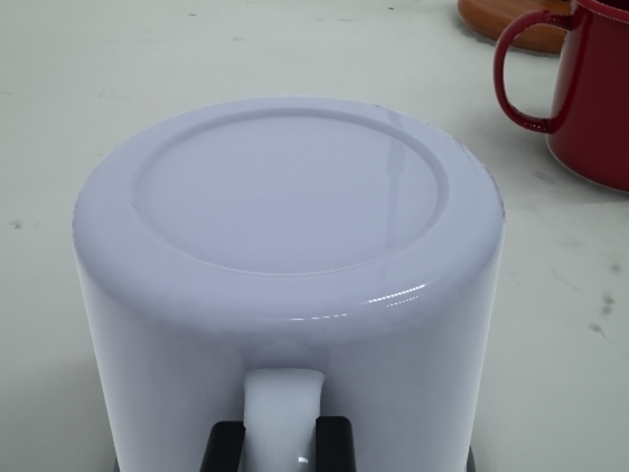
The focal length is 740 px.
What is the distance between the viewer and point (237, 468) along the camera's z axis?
0.115 metres

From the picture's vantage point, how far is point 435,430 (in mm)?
162

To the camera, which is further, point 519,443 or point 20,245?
point 20,245

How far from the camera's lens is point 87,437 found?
0.775 feet

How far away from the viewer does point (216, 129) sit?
19.1 cm

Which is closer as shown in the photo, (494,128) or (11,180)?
(11,180)

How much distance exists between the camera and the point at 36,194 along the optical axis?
35.3 cm

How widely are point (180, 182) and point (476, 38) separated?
0.407 meters

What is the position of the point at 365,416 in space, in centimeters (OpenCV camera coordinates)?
(1.0, 3.5, 14.6)

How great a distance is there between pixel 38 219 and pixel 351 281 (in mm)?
238

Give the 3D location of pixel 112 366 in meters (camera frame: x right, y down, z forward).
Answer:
(-0.043, 0.028, 0.158)

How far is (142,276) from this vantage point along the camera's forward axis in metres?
0.140

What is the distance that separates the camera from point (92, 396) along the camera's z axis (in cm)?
25.0

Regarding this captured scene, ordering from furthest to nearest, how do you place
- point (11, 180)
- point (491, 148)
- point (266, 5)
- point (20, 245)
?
point (266, 5), point (491, 148), point (11, 180), point (20, 245)

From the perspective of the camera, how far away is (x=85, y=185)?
0.168 meters

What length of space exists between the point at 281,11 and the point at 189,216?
17.60 inches

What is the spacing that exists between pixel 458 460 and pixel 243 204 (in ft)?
0.272

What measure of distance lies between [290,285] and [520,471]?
128 millimetres

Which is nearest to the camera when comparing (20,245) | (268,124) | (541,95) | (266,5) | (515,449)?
(268,124)

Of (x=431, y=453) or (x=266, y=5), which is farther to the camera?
(x=266, y=5)

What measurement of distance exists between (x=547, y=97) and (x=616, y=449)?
26.3cm

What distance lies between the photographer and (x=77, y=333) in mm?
275

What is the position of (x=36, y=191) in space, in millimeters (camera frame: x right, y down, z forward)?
(-133, -21, 354)
